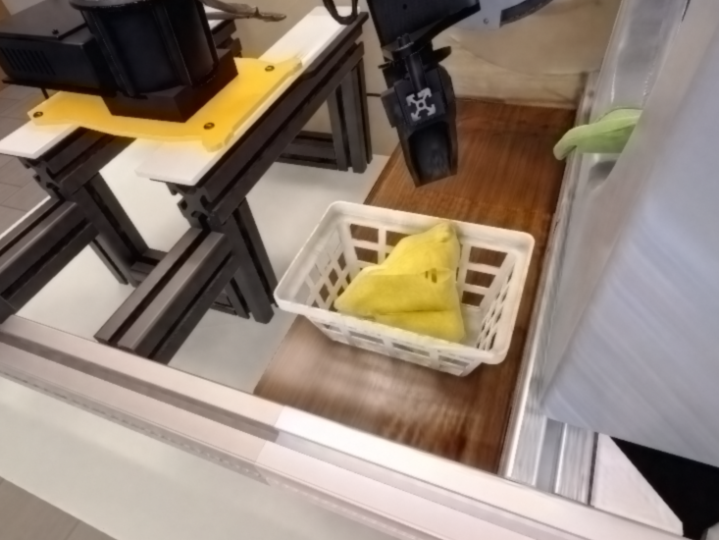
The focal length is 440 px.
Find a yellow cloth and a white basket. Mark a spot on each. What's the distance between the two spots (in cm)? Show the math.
Yellow cloth: pixel (399, 291), depth: about 30.4 cm
White basket: pixel (351, 332), depth: about 32.9 cm
Gap in the image plane: about 4.4 cm
Depth gap = 32.9 - 30.4 = 2.5 cm
Total distance = sqrt(gap in the image plane^2 + depth gap^2) = sqrt(4.4^2 + 2.5^2) = 5.1 cm
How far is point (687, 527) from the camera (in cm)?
23.3
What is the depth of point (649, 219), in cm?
12.7
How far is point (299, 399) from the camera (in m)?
0.302
